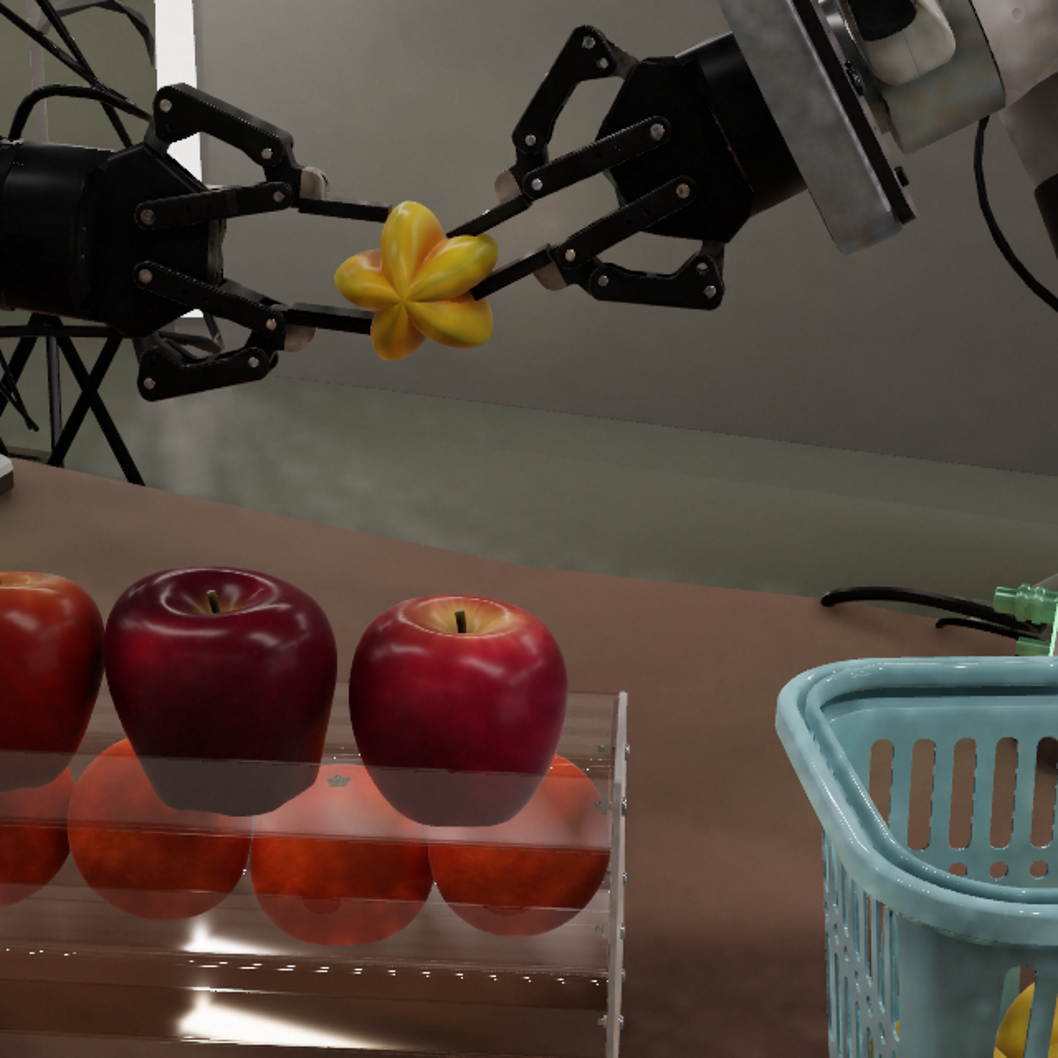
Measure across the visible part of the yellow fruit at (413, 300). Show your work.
Actual size ≈ 6.7 cm
Opposite edges: (409, 355), (421, 205)
Size in pixels = sqrt((421 - 409)^2 + (355 - 205)^2) = 150 px
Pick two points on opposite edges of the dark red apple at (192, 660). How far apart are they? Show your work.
Actual size ≈ 8.0 cm
Opposite edges: (104, 656), (337, 667)
Size in pixels = sqrt((337 - 104)^2 + (667 - 656)^2) = 233 px
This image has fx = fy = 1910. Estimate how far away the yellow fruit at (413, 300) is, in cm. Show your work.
Distance from the camera = focal length * actual size / size in pixels = 1910 * 6.7 / 150 = 85.3 cm
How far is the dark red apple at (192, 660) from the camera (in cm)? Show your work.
Distance from the camera = focal length * actual size / size in pixels = 1910 * 8.0 / 233 = 65.6 cm
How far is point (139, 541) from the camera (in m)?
1.57
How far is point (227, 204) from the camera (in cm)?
81.9
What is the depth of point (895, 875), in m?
0.67
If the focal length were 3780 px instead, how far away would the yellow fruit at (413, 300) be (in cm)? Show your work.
Distance from the camera = focal length * actual size / size in pixels = 3780 * 6.7 / 150 = 168.8 cm
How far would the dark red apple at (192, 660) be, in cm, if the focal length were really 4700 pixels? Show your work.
Distance from the camera = focal length * actual size / size in pixels = 4700 * 8.0 / 233 = 161.4 cm
